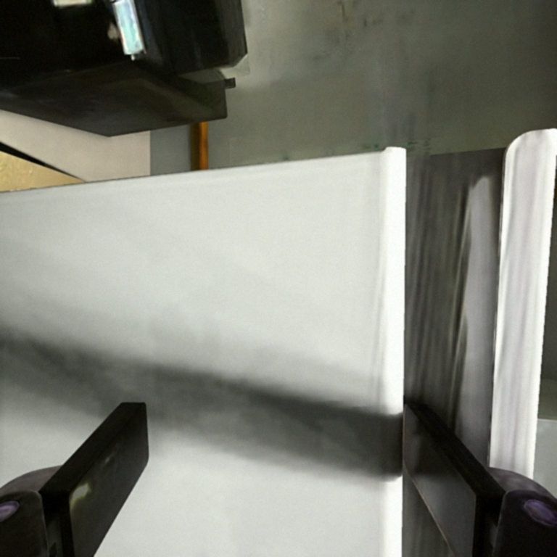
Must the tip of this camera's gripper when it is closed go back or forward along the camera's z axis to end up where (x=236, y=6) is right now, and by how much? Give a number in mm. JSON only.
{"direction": "forward", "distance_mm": 520}

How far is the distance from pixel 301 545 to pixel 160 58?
741mm

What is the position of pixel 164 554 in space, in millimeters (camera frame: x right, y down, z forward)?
(-45, 109, 124)

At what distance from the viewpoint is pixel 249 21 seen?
1128 mm

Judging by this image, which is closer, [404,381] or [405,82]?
[404,381]

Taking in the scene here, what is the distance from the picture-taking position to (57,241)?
116mm

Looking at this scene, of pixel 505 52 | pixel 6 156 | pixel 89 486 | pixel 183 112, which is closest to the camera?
pixel 89 486

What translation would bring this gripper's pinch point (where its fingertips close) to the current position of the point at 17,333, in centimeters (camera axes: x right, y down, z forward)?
(-10.5, -2.6, 1.2)

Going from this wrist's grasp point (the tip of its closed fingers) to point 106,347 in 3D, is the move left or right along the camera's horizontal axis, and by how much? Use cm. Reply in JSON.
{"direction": "left", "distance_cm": 6.3}

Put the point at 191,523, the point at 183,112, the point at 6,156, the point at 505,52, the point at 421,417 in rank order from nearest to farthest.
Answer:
the point at 421,417 < the point at 191,523 < the point at 6,156 < the point at 183,112 < the point at 505,52

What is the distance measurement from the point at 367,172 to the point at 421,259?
33 millimetres

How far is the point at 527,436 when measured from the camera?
0.08m

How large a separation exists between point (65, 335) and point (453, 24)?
129.9 cm

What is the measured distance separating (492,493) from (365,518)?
0.05 meters

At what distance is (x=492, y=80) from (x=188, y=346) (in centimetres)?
121.3

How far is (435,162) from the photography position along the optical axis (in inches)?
3.65

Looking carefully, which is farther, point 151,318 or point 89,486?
point 151,318

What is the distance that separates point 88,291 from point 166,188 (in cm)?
5.0

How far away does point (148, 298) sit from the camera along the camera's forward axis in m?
0.11

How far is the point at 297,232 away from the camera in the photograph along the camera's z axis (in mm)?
92

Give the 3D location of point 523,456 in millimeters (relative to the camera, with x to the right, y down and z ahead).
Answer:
(65, 48, 84)

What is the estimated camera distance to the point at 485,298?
0.09m

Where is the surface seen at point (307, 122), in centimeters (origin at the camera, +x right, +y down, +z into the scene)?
(10.0, -53.2, 107.5)

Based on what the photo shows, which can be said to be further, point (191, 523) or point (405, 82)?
point (405, 82)

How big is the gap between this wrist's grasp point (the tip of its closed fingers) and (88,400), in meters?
0.07

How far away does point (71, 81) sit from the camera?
0.59 m

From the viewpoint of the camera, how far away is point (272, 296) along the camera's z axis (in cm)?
9.6
